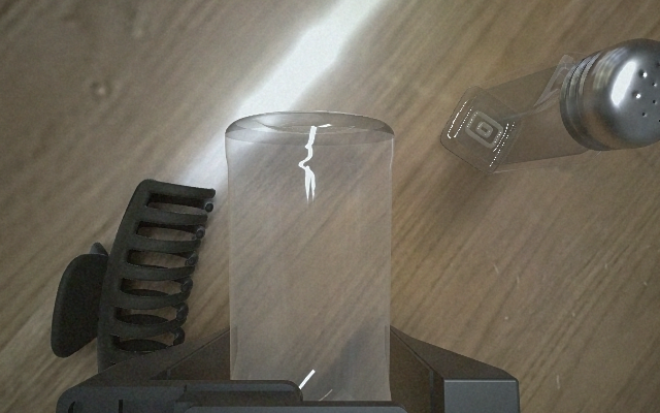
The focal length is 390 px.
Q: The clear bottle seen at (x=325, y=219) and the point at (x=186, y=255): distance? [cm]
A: 8.3
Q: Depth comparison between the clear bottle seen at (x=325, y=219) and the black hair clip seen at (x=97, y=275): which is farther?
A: black hair clip
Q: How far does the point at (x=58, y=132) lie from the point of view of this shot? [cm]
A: 18.2
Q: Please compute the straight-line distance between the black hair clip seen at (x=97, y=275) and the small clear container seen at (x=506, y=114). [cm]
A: 18.2
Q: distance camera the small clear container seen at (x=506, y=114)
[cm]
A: 15.8
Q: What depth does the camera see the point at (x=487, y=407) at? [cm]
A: 10.2
